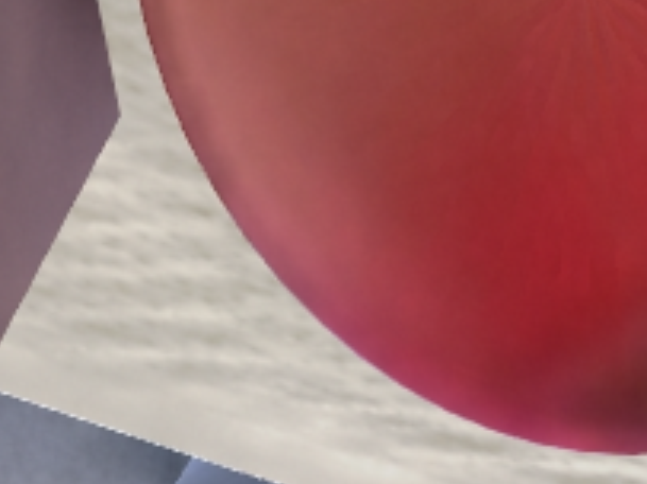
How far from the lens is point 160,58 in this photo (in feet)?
0.250

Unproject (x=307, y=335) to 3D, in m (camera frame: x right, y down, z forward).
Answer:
(-0.002, 0.011, 0.165)

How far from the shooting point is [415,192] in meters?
0.075

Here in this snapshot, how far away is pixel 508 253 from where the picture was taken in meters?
0.075

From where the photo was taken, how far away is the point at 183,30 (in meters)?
0.075

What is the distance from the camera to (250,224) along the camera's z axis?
77 millimetres

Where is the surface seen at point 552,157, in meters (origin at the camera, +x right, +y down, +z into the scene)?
(0.012, -0.004, 0.073)

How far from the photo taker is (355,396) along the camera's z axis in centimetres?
16.6

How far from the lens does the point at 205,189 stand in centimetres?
16.2

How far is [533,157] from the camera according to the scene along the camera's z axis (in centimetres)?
7.3

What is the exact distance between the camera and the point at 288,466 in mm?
169

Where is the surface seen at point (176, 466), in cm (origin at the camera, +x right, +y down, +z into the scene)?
(-6.1, 9.6, 62.2)
